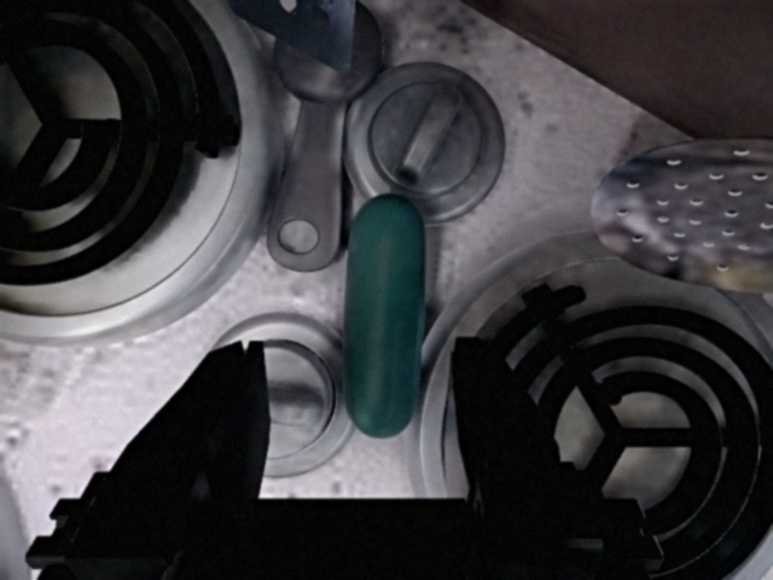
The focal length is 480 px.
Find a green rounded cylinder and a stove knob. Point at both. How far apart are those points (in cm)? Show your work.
Green rounded cylinder: at (388, 359), depth ≈ 13.8 cm
Stove knob: at (413, 158), depth ≈ 14.4 cm
Offset in the image plane ≈ 5.9 cm
Depth offset = 14.4 − 13.8 = 0.6 cm
Straight-line distance = √(offset in the image plane² + depth offset²) = √(5.9² + 0.6²) = 5.9 cm
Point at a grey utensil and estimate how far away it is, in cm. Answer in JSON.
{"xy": [315, 80], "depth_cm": 15.3}
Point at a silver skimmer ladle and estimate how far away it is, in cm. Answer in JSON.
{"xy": [725, 154], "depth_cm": 7.5}
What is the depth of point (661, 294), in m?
0.160
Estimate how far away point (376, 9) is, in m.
0.164
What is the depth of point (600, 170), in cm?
16.6
